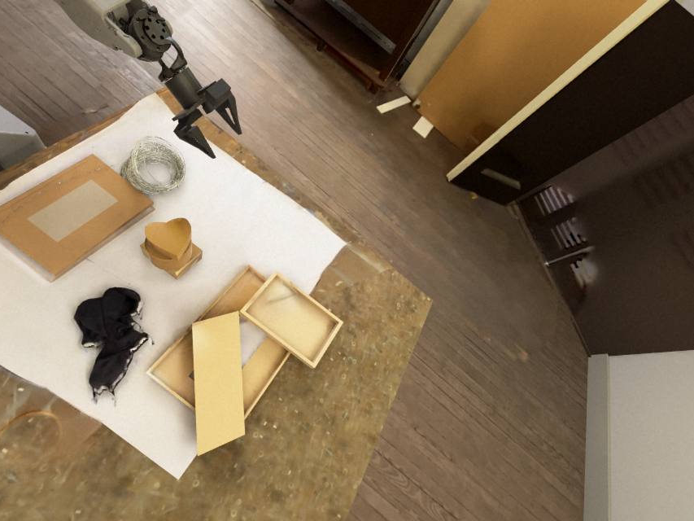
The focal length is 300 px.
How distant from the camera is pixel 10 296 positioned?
0.482 m

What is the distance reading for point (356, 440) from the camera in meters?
0.660

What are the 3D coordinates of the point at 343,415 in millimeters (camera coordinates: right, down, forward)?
(-12, 346, 667)

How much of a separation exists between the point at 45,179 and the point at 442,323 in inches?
73.11

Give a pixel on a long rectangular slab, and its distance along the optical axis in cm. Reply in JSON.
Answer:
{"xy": [220, 366], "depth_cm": 55.7}

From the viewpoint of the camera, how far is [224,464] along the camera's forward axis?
53.7cm

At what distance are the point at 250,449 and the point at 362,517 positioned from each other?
1058 mm

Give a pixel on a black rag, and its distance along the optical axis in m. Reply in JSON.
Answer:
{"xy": [99, 324], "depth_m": 0.514}

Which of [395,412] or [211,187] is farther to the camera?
[395,412]

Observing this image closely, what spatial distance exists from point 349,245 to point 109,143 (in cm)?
64.0

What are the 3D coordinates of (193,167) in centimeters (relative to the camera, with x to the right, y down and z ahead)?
(-39.5, -23.7, 72.8)

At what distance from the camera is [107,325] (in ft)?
1.688

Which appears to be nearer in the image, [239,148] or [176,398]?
[176,398]

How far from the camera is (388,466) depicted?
4.641 feet

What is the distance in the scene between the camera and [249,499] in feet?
1.755

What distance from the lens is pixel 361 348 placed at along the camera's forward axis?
2.450 feet

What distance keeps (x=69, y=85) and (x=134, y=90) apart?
0.288 m

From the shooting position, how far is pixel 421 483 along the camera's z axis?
4.766 ft

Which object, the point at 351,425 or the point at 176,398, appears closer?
the point at 176,398
